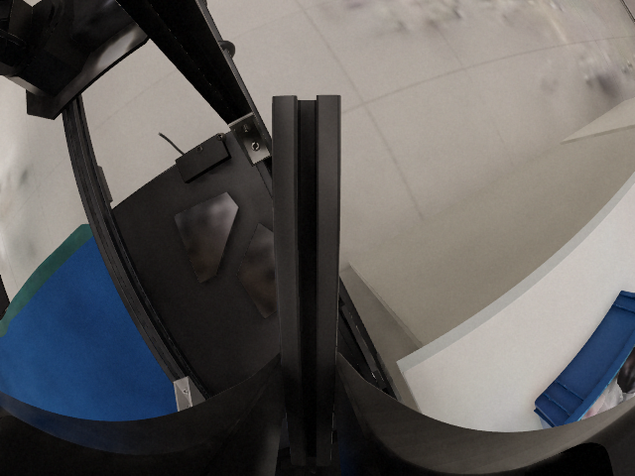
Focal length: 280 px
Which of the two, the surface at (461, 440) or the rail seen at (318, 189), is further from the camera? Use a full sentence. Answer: Between the surface at (461, 440) and the rail seen at (318, 189), the greater distance from the camera belongs to the rail seen at (318, 189).
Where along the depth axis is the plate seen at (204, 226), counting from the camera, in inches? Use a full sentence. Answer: The plate seen at (204, 226) sits 8.9 inches from the camera.
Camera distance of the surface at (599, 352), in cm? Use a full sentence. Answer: The surface at (599, 352) lies at roughly 24.1 centimetres from the camera.
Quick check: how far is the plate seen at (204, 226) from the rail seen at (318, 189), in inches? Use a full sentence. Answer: The distance separating the plate seen at (204, 226) and the rail seen at (318, 189) is roughly 6.9 inches.
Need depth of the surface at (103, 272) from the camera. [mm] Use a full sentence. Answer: The surface at (103, 272) appears at a camera distance of 220 millimetres.
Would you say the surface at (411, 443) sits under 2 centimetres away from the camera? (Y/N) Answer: N
